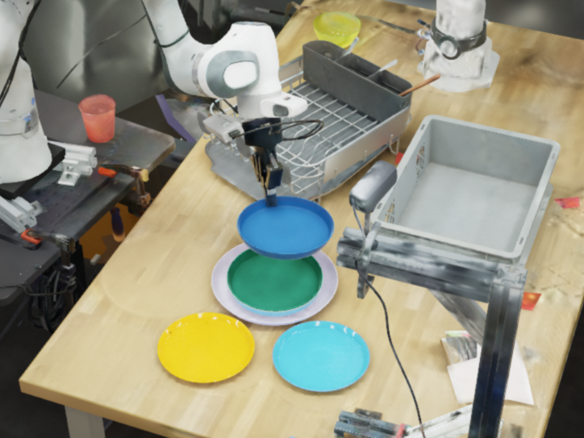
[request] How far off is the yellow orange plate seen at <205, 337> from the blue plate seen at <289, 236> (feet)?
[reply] 0.8 feet
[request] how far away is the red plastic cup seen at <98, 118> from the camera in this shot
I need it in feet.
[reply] 8.4 feet
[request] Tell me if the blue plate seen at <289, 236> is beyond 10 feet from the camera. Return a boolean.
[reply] false
